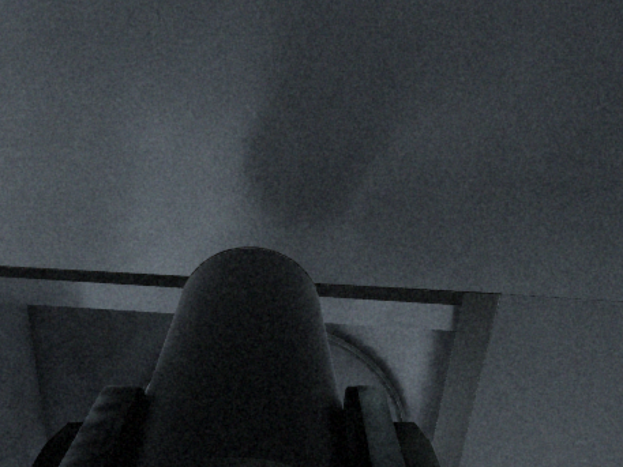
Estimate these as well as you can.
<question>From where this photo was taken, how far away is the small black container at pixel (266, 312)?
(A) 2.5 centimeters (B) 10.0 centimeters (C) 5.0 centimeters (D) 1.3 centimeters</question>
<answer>B</answer>
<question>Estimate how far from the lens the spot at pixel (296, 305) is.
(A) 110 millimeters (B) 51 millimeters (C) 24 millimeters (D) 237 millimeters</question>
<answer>A</answer>
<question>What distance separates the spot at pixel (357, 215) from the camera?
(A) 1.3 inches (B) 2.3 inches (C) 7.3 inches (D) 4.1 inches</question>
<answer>C</answer>
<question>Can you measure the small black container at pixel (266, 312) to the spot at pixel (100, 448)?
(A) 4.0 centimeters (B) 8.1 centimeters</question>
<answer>A</answer>
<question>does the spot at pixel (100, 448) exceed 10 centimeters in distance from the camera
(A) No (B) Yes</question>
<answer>A</answer>
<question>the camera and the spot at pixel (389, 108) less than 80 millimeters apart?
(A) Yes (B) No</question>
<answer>B</answer>
